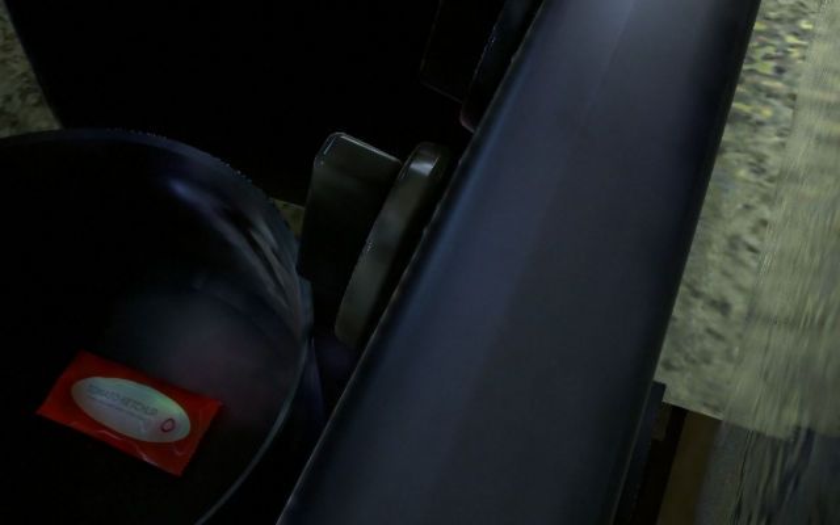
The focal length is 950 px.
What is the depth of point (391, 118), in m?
0.46
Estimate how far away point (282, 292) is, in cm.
39.8
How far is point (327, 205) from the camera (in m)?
0.19
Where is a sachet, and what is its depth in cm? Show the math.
Pixel: (105, 412)
Edge pixels: (112, 444), (143, 374)
Size in the image = √((143 - 112)² + (444 - 374)²) = 77 px
Physical size ≈ 3.4 cm
Depth = focal length × physical size / size in the image = 950 × 3.4 / 77 = 41.9 cm
